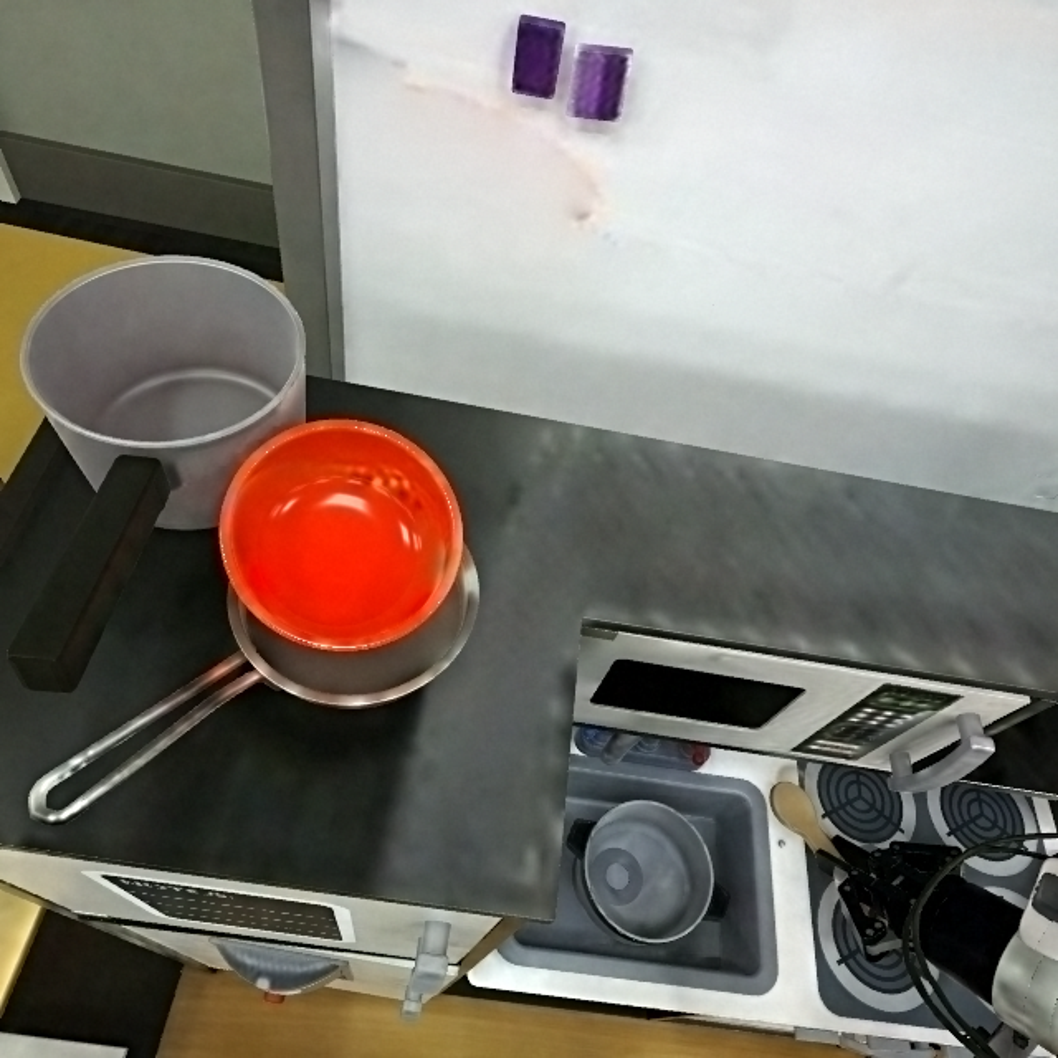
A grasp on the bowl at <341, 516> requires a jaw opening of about 11.3 centimeters.
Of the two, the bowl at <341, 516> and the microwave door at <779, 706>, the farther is the microwave door.
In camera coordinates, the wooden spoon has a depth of 76.4 centimeters.
